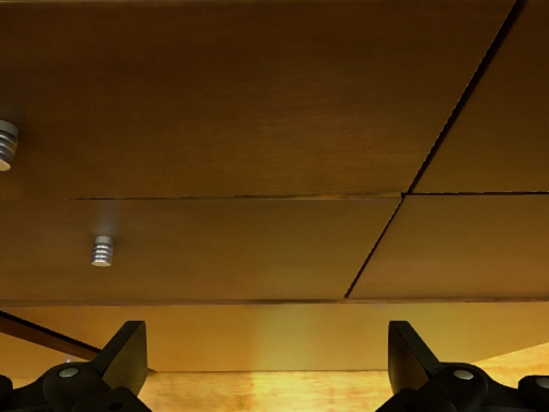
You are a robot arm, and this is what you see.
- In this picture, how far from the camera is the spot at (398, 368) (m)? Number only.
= 0.144
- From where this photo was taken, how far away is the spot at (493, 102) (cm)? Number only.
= 16.8
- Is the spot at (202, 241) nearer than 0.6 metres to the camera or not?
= yes
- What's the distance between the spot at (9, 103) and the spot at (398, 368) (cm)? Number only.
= 16.2
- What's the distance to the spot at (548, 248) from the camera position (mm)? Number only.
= 314
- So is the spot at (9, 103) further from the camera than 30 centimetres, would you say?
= no
